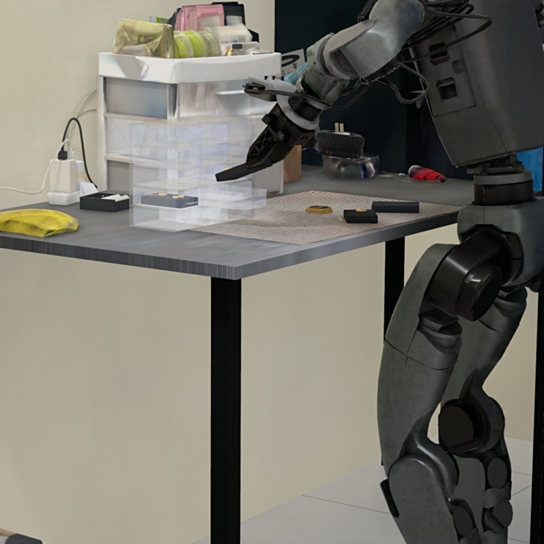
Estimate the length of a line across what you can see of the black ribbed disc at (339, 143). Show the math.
Physical span ~ 8.2 cm
Opposite edges: (317, 141), (362, 147)
Span in the image = sqrt((362 - 317)**2 + (147 - 141)**2) = 45 px
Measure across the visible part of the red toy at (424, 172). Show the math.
Physical span ~ 6.2 cm
Opposite edges: (408, 171), (441, 175)
Span in the image = sqrt((441 - 408)**2 + (175 - 171)**2) = 33 px
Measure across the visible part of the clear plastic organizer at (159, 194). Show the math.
Physical span ~ 17.4 cm
Opposite edges: (187, 116), (200, 227)
Span in the image = sqrt((200 - 187)**2 + (227 - 116)**2) = 112 px
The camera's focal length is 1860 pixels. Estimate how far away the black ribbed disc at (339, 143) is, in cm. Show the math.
Depth = focal length * physical span / span in the image = 1860 * 8.2 / 45 = 338.9 cm
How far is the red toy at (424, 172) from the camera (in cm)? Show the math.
Depth = focal length * physical span / span in the image = 1860 * 6.2 / 33 = 349.5 cm
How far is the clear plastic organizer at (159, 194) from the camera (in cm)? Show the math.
Depth = focal length * physical span / span in the image = 1860 * 17.4 / 112 = 289.0 cm
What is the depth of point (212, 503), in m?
2.594
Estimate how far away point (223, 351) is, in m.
2.543
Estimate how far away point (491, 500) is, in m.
2.960
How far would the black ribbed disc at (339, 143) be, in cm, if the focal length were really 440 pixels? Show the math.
Depth = focal length * physical span / span in the image = 440 * 8.2 / 45 = 80.2 cm
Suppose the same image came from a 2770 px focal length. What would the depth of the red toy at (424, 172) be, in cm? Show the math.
Depth = focal length * physical span / span in the image = 2770 * 6.2 / 33 = 520.4 cm
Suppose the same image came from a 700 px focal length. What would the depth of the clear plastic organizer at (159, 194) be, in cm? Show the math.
Depth = focal length * physical span / span in the image = 700 * 17.4 / 112 = 108.7 cm
